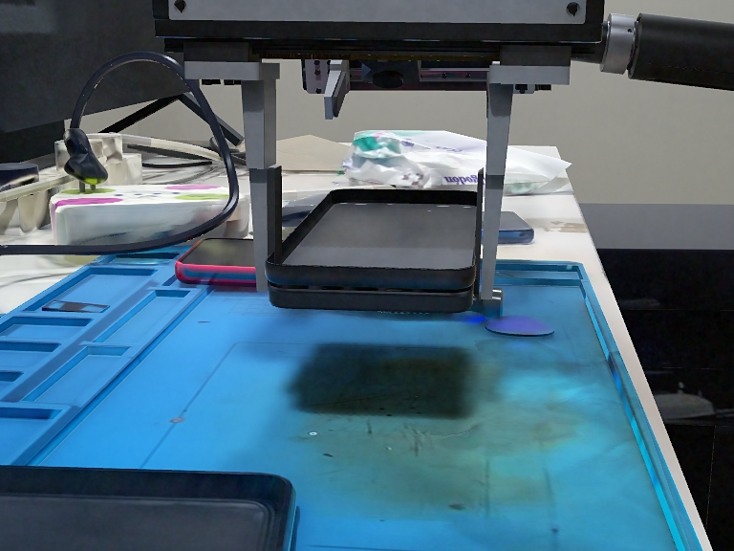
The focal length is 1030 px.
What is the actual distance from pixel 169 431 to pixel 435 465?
103 millimetres

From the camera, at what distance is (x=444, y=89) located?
656 millimetres

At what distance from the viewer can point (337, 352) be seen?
0.48 meters

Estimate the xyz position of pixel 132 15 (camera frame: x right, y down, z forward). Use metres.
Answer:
(-0.248, -0.275, 1.087)

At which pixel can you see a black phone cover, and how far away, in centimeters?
[370,256], 40.2 centimeters

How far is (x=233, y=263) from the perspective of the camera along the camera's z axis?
59.4cm

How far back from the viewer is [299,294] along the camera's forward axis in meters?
0.36

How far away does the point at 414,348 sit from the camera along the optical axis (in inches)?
19.19

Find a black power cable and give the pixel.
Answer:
[202, 229]

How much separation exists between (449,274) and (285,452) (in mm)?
88

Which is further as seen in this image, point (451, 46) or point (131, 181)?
point (131, 181)

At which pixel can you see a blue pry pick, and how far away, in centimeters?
(521,325), 51.6 centimeters

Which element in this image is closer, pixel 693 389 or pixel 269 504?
pixel 269 504

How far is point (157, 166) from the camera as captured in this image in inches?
42.50

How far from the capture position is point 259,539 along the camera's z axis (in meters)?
0.30

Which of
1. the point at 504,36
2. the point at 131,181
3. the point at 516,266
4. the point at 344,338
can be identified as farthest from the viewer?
the point at 131,181

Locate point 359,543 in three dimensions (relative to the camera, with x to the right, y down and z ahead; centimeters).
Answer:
(-0.2, 8.0, 30.5)

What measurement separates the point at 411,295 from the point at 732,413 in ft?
3.04

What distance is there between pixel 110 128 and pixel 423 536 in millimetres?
1069

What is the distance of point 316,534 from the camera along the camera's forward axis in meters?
0.31

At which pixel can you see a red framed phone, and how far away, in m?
(200, 260), 0.599 m
